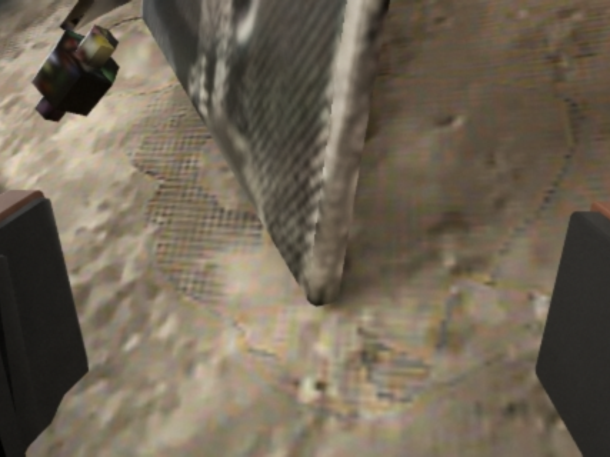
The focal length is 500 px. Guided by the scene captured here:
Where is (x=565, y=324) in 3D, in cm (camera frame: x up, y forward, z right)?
(-1.2, 6.3, 3.3)

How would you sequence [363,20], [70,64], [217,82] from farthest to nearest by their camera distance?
[217,82]
[70,64]
[363,20]

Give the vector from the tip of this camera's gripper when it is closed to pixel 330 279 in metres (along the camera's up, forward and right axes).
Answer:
(-0.005, 0.062, 0.006)

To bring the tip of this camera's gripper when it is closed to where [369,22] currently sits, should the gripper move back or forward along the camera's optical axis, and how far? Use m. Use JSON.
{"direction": "forward", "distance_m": 0.029}

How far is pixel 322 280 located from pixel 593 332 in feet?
0.255

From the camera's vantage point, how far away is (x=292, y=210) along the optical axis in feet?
0.432

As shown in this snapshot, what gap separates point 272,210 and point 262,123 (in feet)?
0.079

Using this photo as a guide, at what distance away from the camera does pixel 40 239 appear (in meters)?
0.061

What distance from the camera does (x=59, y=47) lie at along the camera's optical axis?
12.8 cm

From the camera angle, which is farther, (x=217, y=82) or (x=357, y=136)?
(x=217, y=82)

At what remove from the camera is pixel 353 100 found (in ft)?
0.345

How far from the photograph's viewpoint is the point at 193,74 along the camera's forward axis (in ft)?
0.584

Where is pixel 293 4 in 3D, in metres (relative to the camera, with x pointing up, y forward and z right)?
(0.050, 0.112, -0.003)

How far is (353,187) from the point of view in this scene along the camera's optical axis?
11.8 centimetres

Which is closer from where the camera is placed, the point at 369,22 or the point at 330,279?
the point at 369,22

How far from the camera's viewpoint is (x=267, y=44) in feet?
0.414

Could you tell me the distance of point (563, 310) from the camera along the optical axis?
0.209ft

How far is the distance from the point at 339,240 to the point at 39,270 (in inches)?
2.97

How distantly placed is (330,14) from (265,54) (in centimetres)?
3.2

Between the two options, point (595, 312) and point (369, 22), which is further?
point (369, 22)

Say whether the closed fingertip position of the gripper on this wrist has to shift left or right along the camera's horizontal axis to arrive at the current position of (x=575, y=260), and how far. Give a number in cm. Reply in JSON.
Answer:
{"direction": "right", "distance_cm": 3.2}

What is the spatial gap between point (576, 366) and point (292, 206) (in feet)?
0.271

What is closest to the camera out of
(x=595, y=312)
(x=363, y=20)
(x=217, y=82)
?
(x=595, y=312)

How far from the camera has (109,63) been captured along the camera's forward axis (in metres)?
0.139

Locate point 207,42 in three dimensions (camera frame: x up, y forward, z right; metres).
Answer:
(0.059, 0.161, -0.031)

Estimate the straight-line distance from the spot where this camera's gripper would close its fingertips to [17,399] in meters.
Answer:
0.037
